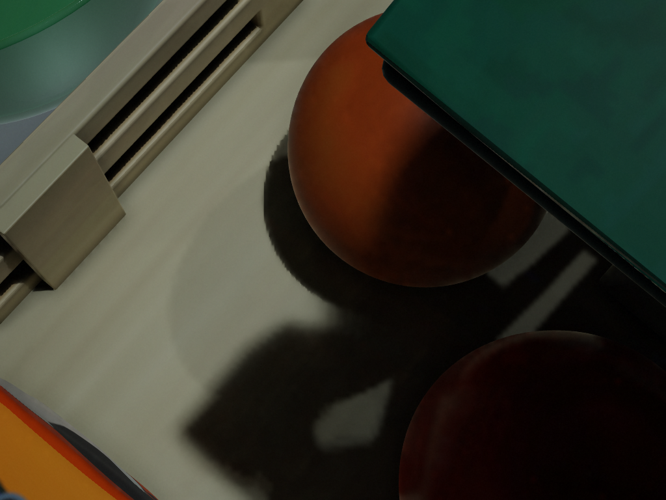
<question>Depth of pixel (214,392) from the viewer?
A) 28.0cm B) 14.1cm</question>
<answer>A</answer>
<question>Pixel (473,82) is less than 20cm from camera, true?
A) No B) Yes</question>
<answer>B</answer>
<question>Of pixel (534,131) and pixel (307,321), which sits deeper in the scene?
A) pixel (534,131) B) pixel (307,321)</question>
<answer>B</answer>
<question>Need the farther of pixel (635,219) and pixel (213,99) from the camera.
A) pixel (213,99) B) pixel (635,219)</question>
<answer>A</answer>
